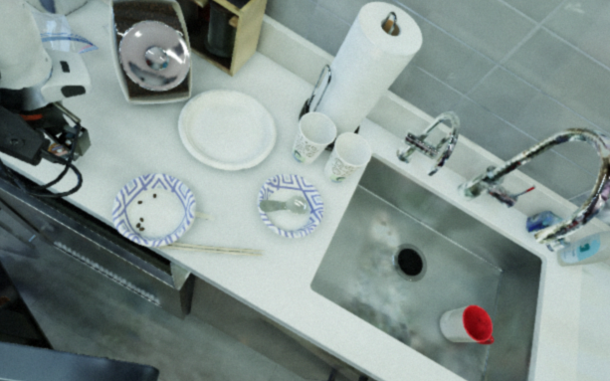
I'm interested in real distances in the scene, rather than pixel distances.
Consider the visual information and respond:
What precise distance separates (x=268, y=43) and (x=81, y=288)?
116.3 centimetres

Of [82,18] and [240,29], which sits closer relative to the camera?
[240,29]

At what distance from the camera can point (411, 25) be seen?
71.4 centimetres

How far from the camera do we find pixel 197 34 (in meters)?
0.955

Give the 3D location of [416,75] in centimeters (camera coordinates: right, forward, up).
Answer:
(26.8, 87.7, 27.7)

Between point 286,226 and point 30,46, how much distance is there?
0.537 metres

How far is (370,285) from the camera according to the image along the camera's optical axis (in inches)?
39.22

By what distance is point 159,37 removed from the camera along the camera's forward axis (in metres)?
0.696

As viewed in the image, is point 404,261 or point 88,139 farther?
point 404,261

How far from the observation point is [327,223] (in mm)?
848

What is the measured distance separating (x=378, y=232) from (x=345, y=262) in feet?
0.484

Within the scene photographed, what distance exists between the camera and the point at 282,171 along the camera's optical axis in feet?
2.854

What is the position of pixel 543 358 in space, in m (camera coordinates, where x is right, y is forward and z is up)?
(0.567, 0.865, -0.399)

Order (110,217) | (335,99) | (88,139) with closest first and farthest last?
(88,139), (110,217), (335,99)

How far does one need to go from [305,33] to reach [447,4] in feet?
1.130

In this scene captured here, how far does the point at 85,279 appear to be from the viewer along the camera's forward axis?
1406 mm

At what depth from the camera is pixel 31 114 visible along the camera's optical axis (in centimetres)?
53.8
